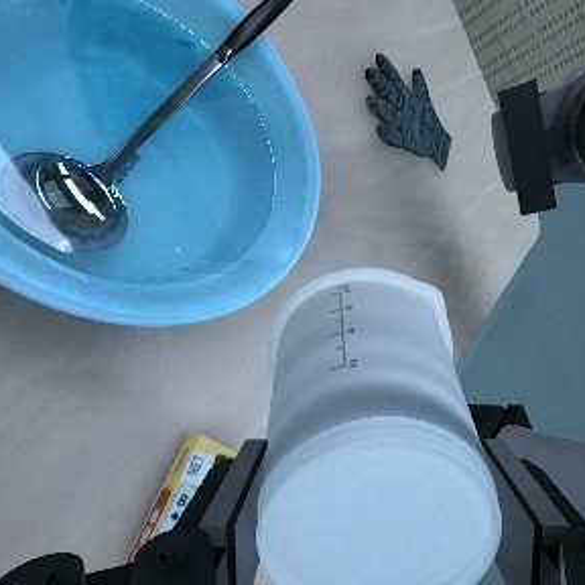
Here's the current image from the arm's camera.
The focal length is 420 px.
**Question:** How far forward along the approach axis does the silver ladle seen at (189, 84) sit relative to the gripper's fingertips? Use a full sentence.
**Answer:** For the fingertips to be even with the silver ladle seen at (189, 84), the arm must advance 8.4 in.

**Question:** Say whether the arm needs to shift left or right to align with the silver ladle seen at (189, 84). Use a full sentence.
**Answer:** With the gripper as reference, the silver ladle seen at (189, 84) sits to the left.

